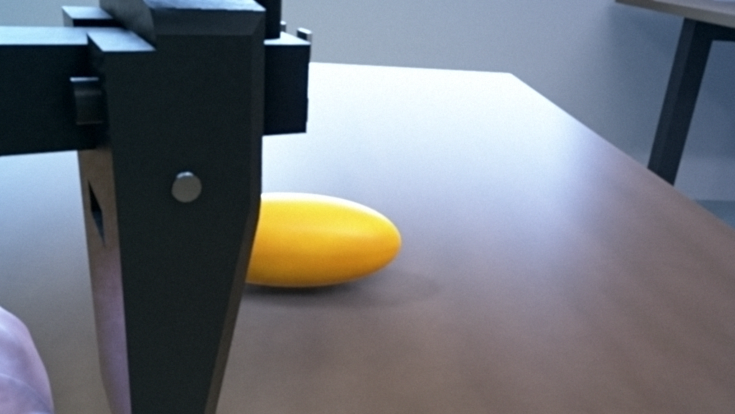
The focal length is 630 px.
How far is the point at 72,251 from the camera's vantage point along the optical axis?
0.165 m

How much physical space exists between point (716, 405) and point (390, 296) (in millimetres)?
72

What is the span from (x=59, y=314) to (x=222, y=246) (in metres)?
0.096

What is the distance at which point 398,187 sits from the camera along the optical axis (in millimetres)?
224

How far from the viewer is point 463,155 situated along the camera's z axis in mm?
266

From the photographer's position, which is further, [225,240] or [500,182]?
[500,182]

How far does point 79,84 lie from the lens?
0.170ft

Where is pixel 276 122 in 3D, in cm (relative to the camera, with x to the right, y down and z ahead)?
(-1.0, -0.9, 6.9)

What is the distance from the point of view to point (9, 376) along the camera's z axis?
0.064 m

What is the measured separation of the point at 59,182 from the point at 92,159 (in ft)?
0.531

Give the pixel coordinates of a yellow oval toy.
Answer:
[363, 237]

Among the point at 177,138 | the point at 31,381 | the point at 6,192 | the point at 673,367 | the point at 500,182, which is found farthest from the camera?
the point at 500,182

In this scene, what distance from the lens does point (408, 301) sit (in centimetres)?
15.2

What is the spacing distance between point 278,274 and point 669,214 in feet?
0.478

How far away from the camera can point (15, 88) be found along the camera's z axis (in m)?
0.055

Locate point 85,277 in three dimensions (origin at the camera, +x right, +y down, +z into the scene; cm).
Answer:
(-6.9, 1.7, 15.2)

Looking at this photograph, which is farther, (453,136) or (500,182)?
(453,136)

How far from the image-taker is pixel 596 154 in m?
0.280
